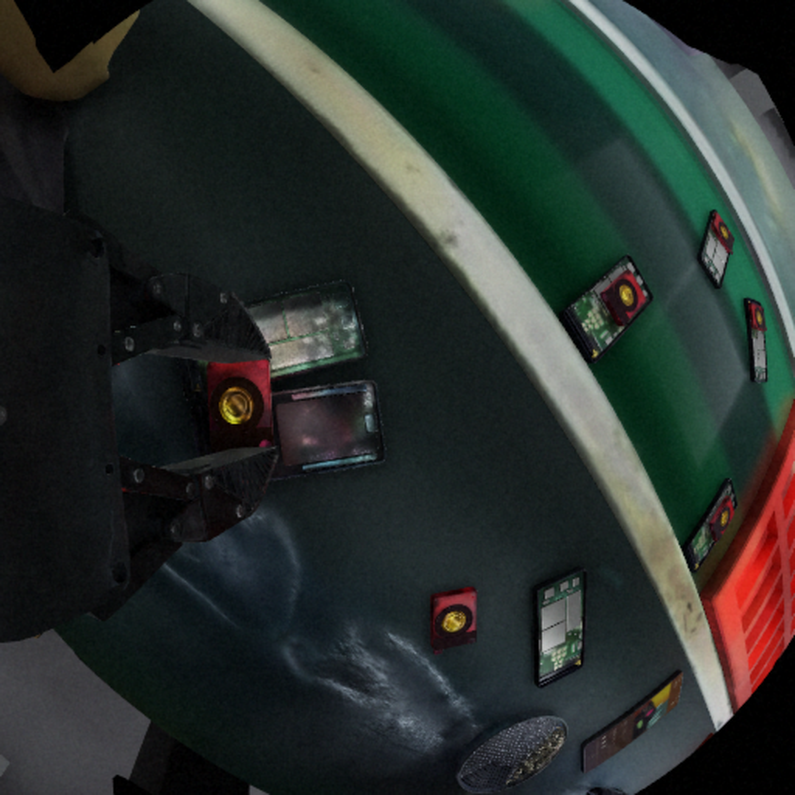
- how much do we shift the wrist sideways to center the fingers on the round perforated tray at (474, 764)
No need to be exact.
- Right 14cm
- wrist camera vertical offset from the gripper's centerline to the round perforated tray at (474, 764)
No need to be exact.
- Down 34cm
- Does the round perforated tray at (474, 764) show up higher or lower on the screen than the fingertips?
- Lower
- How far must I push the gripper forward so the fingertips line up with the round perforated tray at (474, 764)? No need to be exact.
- About 7cm
